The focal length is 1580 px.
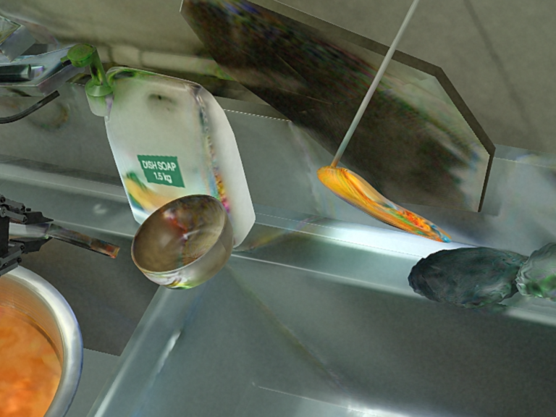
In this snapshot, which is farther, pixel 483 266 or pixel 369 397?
pixel 369 397

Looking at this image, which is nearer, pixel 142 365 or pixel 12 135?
pixel 142 365

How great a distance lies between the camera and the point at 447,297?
177.3 centimetres

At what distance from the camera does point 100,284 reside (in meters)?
2.012

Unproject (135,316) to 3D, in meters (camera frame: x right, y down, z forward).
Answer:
(-0.184, 0.138, 2.029)

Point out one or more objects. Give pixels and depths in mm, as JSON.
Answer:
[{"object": "orange teardrop", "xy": [383, 207], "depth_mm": 1621}, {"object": "dark scourer", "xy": [434, 280], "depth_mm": 1776}, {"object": "black rod", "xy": [18, 72], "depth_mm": 1873}]

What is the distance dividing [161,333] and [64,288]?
0.915ft

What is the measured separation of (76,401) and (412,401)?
1.435 feet

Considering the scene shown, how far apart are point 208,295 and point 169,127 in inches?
8.57

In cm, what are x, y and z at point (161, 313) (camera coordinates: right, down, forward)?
(-13.6, 12.1, 183.2)

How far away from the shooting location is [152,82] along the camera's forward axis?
176.7 centimetres

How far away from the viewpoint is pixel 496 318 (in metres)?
1.779

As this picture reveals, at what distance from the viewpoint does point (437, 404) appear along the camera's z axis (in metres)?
1.922

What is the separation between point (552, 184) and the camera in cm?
171.5

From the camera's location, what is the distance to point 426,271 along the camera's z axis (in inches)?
70.39

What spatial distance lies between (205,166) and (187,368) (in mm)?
241

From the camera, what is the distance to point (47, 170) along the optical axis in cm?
201.8
